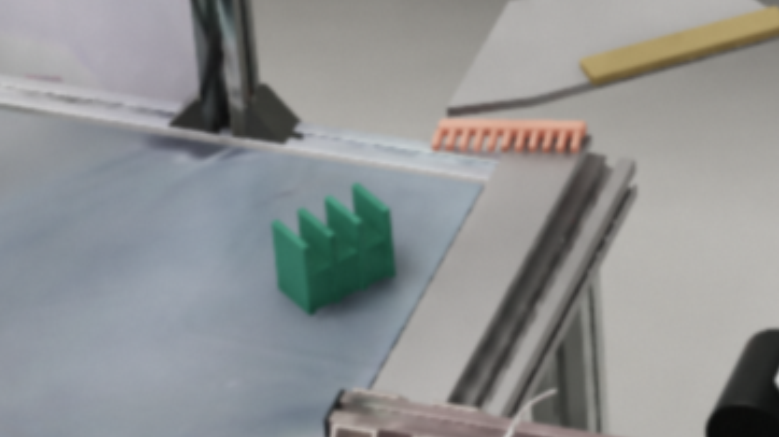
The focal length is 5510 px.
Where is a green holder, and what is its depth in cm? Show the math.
Position in the image: (321, 257)
Opposite edges: (277, 274), (391, 222)
Span in the image = sqrt((391 - 277)**2 + (274 - 222)**2) = 125 px
Actual span ~ 7.7 cm
Depth = focal length * actual span / span in the image = 5510 * 7.7 / 125 = 339.4 cm
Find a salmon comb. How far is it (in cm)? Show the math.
Position in the image: (517, 128)
Opposite edges: (435, 135), (585, 135)
Span in the image = 585 - 435 = 150 px
Actual span ~ 9.7 cm
Depth = focal length * actual span / span in the image = 5510 * 9.7 / 150 = 356.3 cm
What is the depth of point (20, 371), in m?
3.327
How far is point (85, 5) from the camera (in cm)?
355.0
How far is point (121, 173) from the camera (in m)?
3.486
